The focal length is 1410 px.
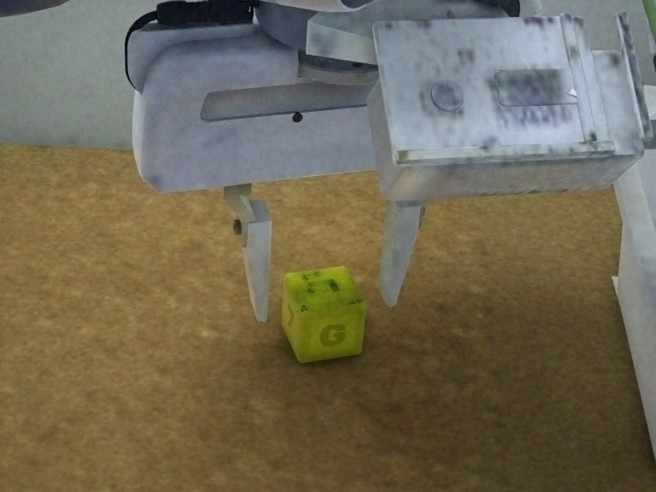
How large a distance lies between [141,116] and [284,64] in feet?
0.234

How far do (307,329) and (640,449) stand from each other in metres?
0.183

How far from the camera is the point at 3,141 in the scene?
3.030 feet

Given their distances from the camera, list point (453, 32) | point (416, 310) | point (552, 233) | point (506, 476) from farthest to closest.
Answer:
point (552, 233) > point (416, 310) > point (506, 476) > point (453, 32)

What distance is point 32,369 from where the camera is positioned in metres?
0.744

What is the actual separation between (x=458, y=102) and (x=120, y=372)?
0.909ft

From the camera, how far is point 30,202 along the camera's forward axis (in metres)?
0.871

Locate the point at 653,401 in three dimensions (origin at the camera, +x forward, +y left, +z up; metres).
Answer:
(0.713, -0.165, -0.079)

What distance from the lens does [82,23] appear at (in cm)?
87.4

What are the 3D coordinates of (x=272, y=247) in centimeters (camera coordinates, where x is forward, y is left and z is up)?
(84.8, 3.3, -0.1)

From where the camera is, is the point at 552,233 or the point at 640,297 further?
the point at 552,233

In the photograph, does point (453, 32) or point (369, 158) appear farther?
point (369, 158)

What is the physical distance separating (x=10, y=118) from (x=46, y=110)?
0.081ft

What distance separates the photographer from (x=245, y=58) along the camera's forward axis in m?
0.642

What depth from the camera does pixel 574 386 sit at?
76.1cm

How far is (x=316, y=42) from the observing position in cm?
59.1

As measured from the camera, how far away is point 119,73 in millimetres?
894
